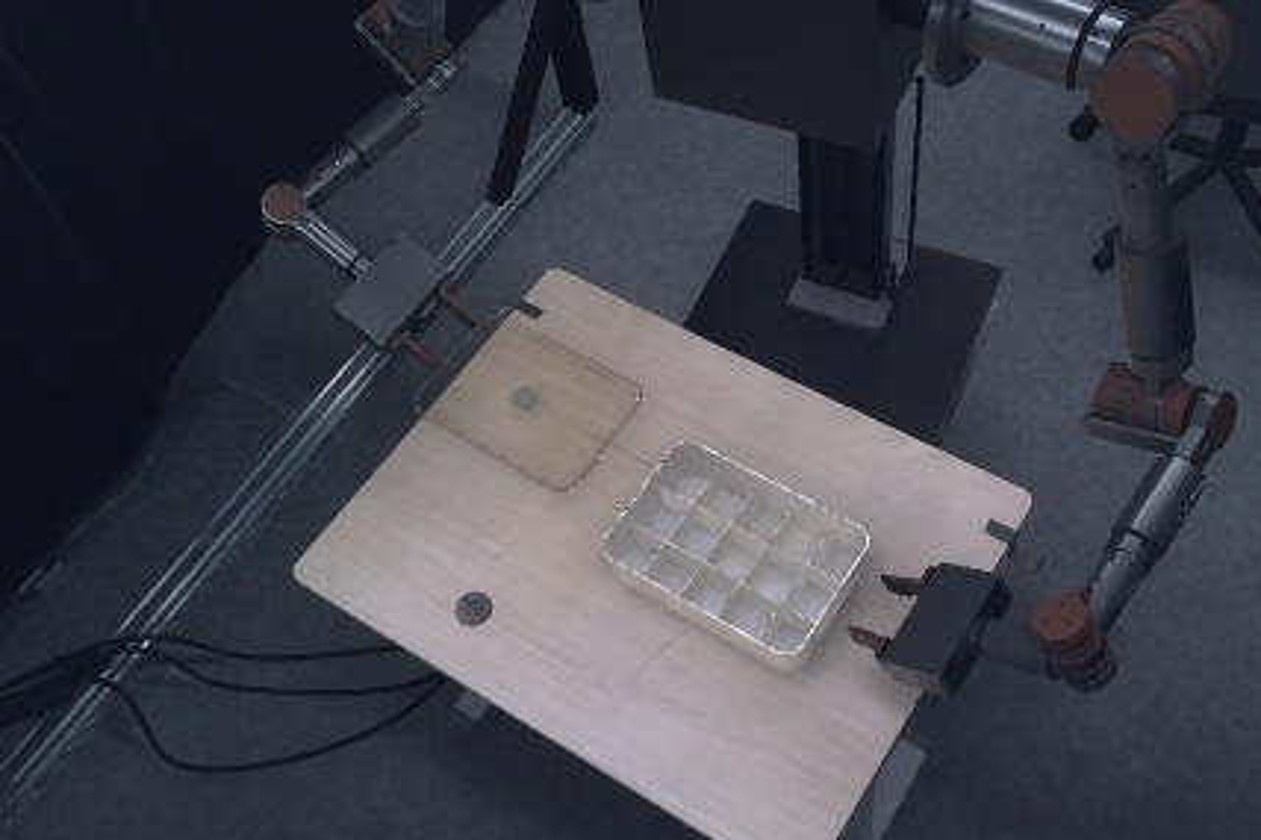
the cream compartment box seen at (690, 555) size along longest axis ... 0.31 m
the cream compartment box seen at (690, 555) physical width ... 0.21 m
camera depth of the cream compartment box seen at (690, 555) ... 1.68 m
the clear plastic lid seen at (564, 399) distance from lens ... 1.86 m
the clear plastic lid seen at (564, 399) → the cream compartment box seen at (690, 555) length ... 0.33 m
